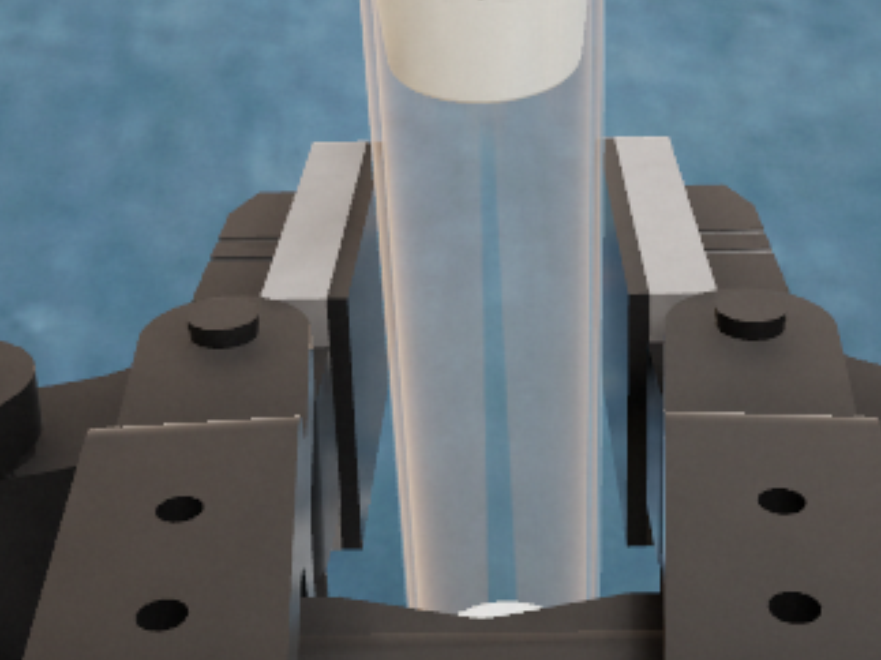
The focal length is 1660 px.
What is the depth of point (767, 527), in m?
0.08
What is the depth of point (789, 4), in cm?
43.4
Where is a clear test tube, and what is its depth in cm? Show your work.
Position in the image: (530, 306)
Edge pixels: (379, 256), (602, 256)
Size in the image = 602 − 379 = 223 px
Real size ≈ 2.0 cm
Distance = focal length × real size / size in the image = 1660 × 2.0 / 223 = 14.9 cm
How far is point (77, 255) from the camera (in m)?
0.37
